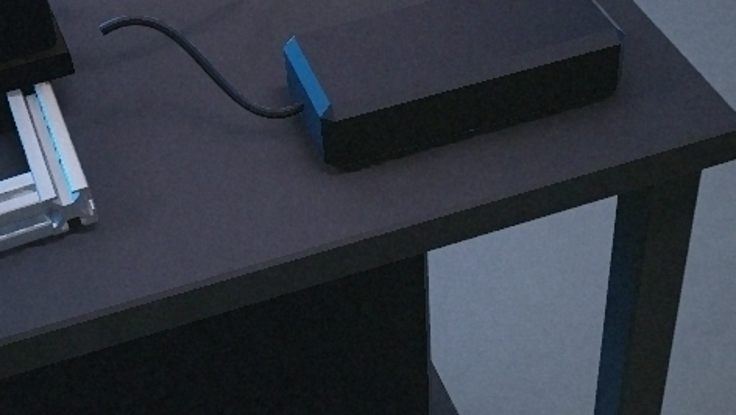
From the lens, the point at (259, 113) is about 0.55 m away.
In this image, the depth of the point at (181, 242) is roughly 0.52 m.
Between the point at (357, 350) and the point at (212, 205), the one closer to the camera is the point at (212, 205).
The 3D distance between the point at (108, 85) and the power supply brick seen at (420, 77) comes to 0.16 m.
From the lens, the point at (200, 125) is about 0.57 m away.
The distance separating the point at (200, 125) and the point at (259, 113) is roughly 0.04 m.
